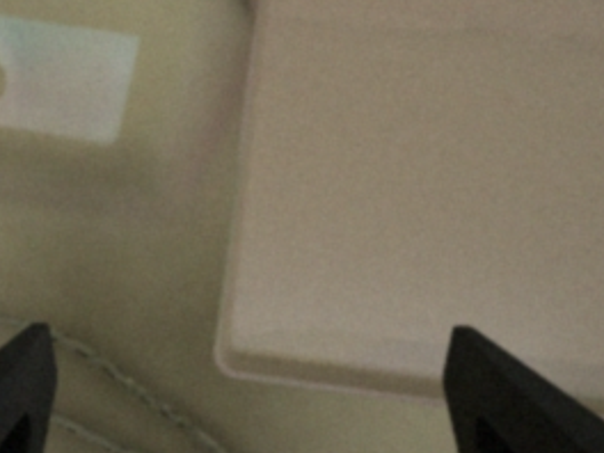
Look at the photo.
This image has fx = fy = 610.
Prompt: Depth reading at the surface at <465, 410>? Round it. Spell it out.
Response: Eleven centimetres

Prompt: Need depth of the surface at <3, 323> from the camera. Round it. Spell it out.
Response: Twenty-one centimetres

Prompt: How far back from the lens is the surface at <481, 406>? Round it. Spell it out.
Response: Ten centimetres

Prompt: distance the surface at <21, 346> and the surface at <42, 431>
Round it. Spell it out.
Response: Two centimetres

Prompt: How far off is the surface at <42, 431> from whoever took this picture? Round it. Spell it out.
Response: Eleven centimetres

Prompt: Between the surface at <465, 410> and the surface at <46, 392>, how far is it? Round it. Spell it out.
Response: Seven centimetres

